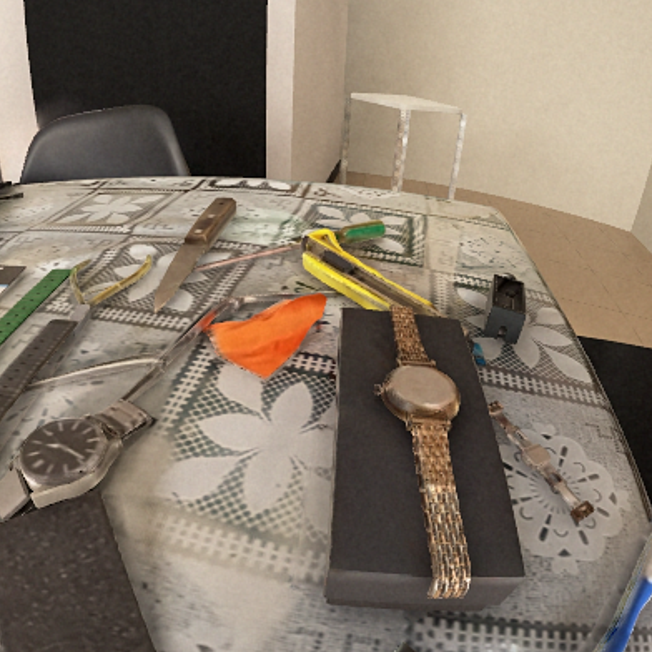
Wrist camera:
**Depth reading at the wooden handled knife at [175, 273]? [mm]**
Somewhere near 336 millimetres.

**Could you estimate how far the black box at [386, 476] is from the camera? [mm]**
Roughly 158 millimetres from the viewpoint.

**Where along the depth axis is the spot at [10, 315], counting from the camera? [mm]**
The spot at [10, 315] sits about 285 millimetres away.

**depth of the spot at [105, 155]
[mm]**
797 millimetres from the camera.

**Which is nearest the camera out of the spot at [2, 644] and the spot at [235, 351]?**
The spot at [2, 644] is in front.

**What distance is the spot at [79, 564] from the camera at? [mm]**
That's 143 millimetres.

**I want to know how far the black box at [386, 476] is from the wooden handled knife at [175, 273]. [mm]**
Looks like 241 millimetres.

